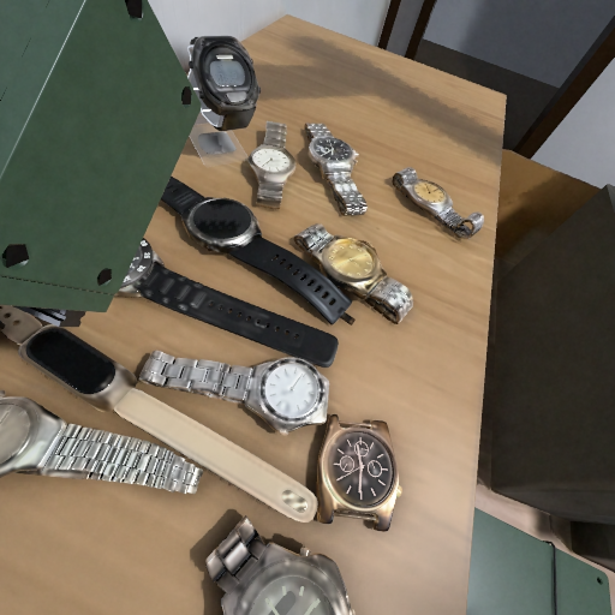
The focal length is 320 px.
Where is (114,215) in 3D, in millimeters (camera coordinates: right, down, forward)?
(-50, -24, 81)

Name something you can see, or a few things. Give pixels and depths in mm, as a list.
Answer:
- beige fitness band (262, 484): 142 mm
- black digital watch (237, 100): 217 mm
- black round smartwatch (242, 228): 215 mm
- silver watch (272, 389): 161 mm

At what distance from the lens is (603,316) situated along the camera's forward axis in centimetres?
82.2

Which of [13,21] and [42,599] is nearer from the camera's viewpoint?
[13,21]

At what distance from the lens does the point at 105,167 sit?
7.3 centimetres

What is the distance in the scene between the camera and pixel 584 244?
1005 millimetres

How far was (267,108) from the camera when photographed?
1.075ft

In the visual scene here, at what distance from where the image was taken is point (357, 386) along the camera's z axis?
183 mm

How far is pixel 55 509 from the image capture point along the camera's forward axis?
0.433ft

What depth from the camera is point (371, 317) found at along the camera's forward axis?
210 mm

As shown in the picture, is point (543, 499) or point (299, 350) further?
point (543, 499)

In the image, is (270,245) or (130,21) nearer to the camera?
(130,21)

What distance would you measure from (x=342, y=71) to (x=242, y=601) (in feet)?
1.668

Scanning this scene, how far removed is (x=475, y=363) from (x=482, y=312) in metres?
0.044

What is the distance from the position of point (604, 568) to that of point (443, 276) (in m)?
1.270

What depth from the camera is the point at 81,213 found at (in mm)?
71

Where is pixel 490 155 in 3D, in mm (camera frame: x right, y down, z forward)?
(206, -171, 354)
